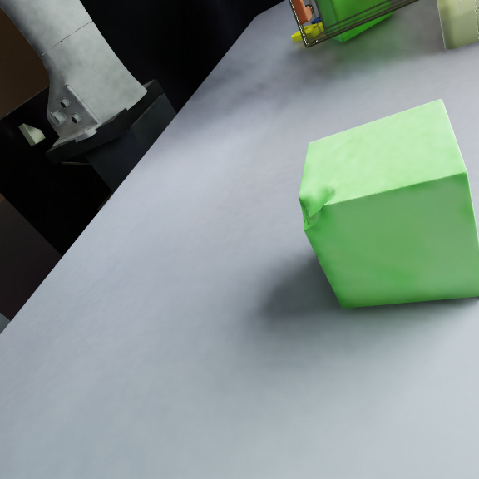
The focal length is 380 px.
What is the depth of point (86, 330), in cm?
24.3
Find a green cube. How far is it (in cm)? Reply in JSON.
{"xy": [422, 223], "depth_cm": 11.7}
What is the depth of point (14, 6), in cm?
57.1
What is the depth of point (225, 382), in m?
0.158
